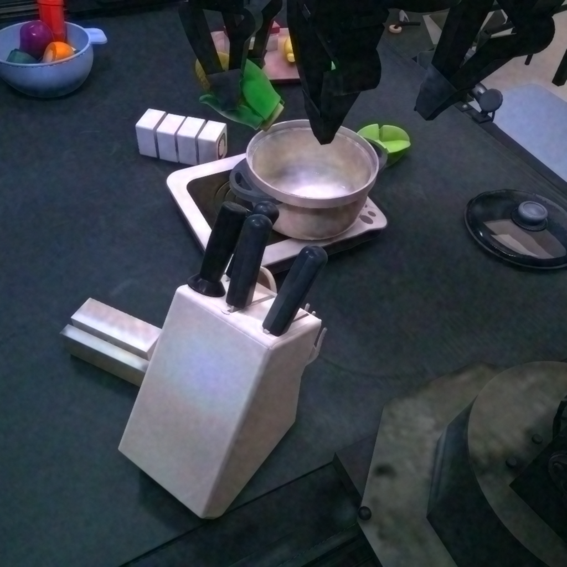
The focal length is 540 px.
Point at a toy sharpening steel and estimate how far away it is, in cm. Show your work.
Position in the image: (217, 259)
Opposite edges: (202, 294), (243, 207)
Span in pixels = sqrt((243 - 202)^2 + (294 - 207)^2) = 96 px
Actual span ≈ 5.4 cm
Depth = focal length * actual span / span in pixels = 540 * 5.4 / 96 = 30.4 cm
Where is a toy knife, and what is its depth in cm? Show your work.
Position in the image: (281, 318)
Opposite edges: (275, 336), (321, 247)
Span in pixels = sqrt((321 - 275)^2 + (336 - 247)^2) = 100 px
Actual span ≈ 5.4 cm
Depth = focal length * actual span / span in pixels = 540 * 5.4 / 100 = 29.2 cm
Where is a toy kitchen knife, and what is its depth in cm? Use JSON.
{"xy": [243, 278], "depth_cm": 29.8}
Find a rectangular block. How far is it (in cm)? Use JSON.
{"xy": [127, 365], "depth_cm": 39.6}
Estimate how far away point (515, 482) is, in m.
0.265
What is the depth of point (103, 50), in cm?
76.8
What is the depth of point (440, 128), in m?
0.683
